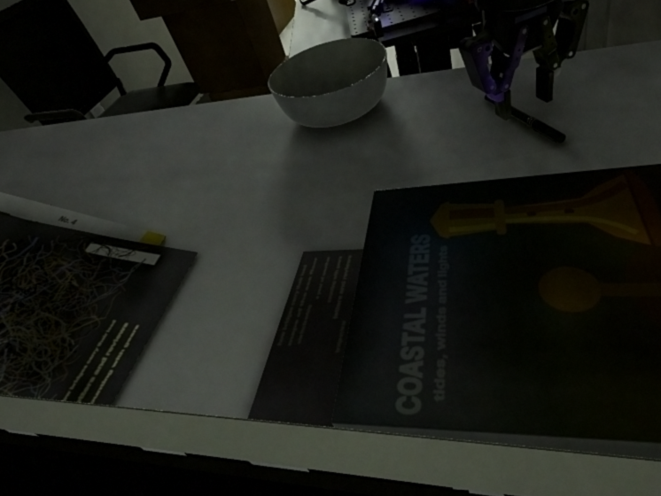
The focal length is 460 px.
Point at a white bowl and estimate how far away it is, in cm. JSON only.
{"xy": [297, 85], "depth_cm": 70.8}
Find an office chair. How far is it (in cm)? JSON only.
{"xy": [9, 42], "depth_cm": 160.2}
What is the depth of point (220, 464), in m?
0.227
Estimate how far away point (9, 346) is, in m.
0.426
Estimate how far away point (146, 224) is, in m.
0.580
